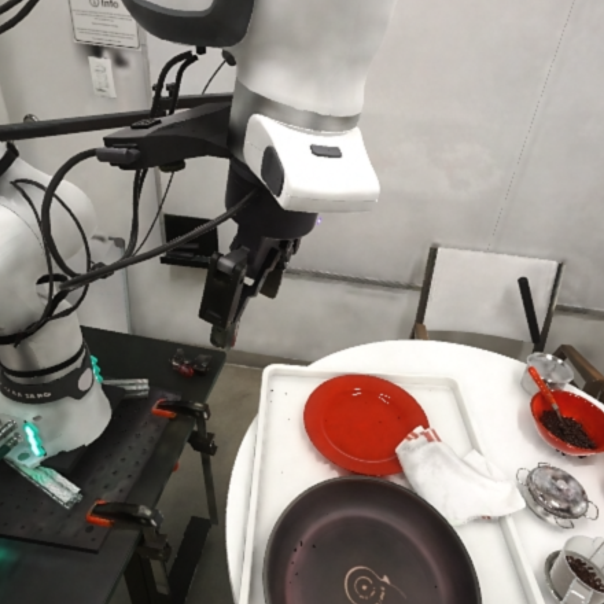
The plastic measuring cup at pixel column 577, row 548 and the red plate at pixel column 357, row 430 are 15.9 inches apart.
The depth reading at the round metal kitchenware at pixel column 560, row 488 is 31.5 inches.
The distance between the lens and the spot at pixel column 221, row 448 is 68.1 inches.
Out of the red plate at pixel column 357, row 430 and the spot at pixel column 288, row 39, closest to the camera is the spot at pixel column 288, row 39.
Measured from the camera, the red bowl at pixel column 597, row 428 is 37.7 inches away.
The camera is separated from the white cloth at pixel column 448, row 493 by 32.1 inches.
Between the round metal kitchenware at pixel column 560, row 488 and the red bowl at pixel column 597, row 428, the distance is 9.3 inches.
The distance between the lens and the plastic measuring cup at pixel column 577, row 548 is 28.3 inches.
